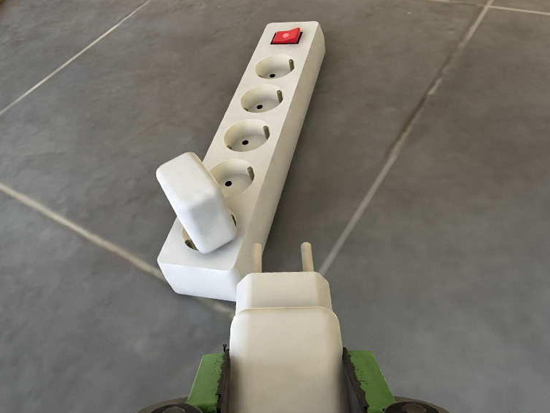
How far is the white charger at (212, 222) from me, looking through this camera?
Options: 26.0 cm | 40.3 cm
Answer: 26.0 cm
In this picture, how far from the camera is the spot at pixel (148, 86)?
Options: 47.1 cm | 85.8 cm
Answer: 47.1 cm
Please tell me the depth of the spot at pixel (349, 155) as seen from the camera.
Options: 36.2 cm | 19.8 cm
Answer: 36.2 cm
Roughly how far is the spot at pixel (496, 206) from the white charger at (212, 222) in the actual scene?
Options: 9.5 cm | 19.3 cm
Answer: 19.3 cm
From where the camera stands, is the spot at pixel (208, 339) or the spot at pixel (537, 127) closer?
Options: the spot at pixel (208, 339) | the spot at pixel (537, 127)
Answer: the spot at pixel (208, 339)
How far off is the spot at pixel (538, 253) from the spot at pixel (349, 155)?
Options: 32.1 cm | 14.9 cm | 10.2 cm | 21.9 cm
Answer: 14.9 cm
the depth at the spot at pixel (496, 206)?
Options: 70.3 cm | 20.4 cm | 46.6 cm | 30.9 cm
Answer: 30.9 cm
